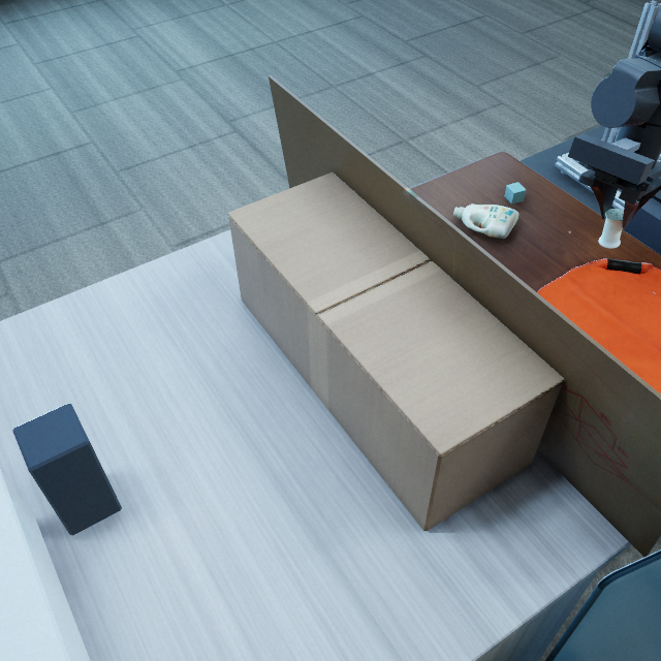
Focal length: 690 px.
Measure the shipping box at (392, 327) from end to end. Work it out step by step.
True size ≈ 51.6 cm
Edges: (284, 191), (511, 476)
Size in the image = √((511 − 284)² + (476 − 191)²) = 364 px
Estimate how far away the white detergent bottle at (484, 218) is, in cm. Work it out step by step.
True size ≈ 9.7 cm
Edges: (453, 212), (515, 225)
Size in the image = √((515 − 453)² + (225 − 212)²) = 63 px
Distance from the camera = focal length × true size / size in the image = 690 × 9.7 / 63 = 106.2 cm
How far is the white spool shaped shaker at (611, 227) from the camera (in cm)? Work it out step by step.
True size ≈ 5.7 cm
Edges: (608, 248), (614, 208)
Size in the image = √((614 − 608)² + (248 − 208)²) = 40 px
Distance from the camera = focal length × true size / size in the image = 690 × 5.7 / 40 = 98.3 cm
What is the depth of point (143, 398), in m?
1.01
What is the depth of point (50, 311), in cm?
113.2
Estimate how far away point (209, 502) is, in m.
0.90
